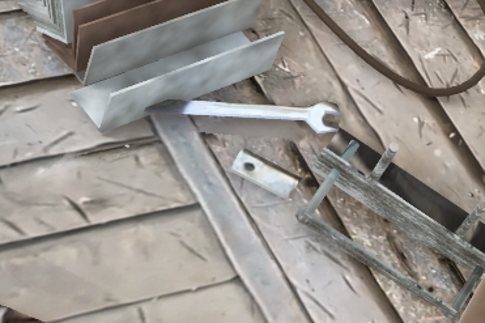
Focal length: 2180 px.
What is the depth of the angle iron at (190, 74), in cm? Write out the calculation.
Physical span ≈ 18.0 cm
Endpoints: (83, 113), (281, 42)
Span in pixels = √((281 − 83)² + (113 − 42)²) = 210 px
Depth = focal length × physical span ÷ span in pixels = 2180 × 18.0 ÷ 210 = 186.9 cm
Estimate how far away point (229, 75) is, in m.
1.804
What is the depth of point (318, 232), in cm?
174.1
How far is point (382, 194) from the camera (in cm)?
174.3
